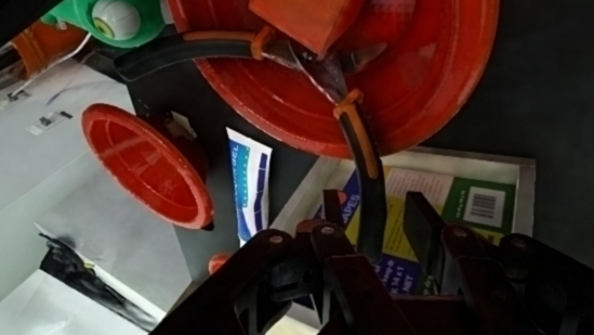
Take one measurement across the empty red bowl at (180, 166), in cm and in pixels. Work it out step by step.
Real size ~ 15.5 cm
Opposite edges: (99, 103), (213, 216)
Size in the image = sqrt((213 - 99)**2 + (216 - 103)**2) = 161 px
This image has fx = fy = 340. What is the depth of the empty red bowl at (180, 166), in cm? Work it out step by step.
Distance from the camera = focal length * real size / size in the image = 340 * 15.5 / 161 = 32.7 cm
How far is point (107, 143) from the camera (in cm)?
40.2
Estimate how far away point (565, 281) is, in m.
0.102
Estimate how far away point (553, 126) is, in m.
0.191
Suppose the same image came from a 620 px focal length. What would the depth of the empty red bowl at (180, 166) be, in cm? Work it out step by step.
Distance from the camera = focal length * real size / size in the image = 620 * 15.5 / 161 = 59.7 cm
